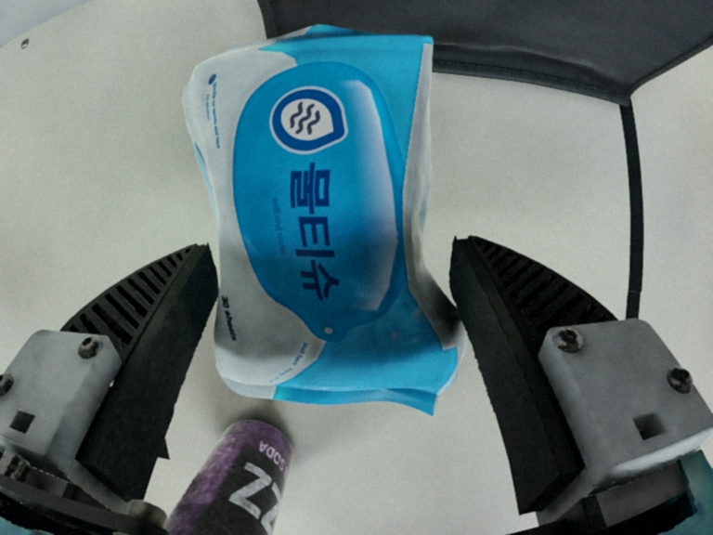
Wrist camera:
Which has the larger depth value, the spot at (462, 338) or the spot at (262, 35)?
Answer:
the spot at (262, 35)
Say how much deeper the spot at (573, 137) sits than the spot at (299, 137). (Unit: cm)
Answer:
14.5 cm
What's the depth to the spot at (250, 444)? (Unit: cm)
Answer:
20.3 cm
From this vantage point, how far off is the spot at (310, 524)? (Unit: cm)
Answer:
24.8 cm
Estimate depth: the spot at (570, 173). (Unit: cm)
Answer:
23.2 cm
